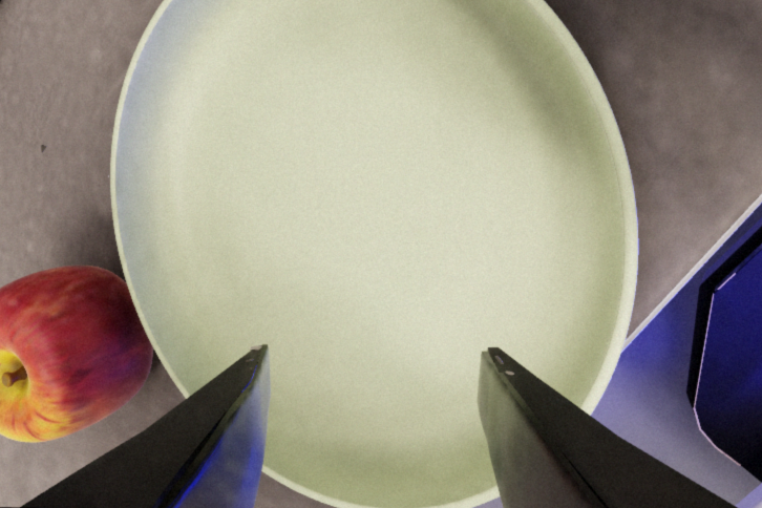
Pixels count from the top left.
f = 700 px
What lateral offset do the fingertips have to make up to be aligned with the red apple? No need to be exact.
Answer: 4 in to the left.
The point at (506, 125) and the point at (260, 64), which one is more close to the robot fingers?
Answer: That's the point at (506, 125).
gripper axis vs the point at (290, 278): inside 0.8 in? Write 1 for yes and 0 for no.
Answer: 0
how far forward along the approach axis is the red apple relative to the finger tips
No need to be exact.
Answer: 5 in or so.
Still short of the point at (290, 278) after the jaws advance 6 in straight ahead? Write 1 for yes and 0 for no.
Answer: 0
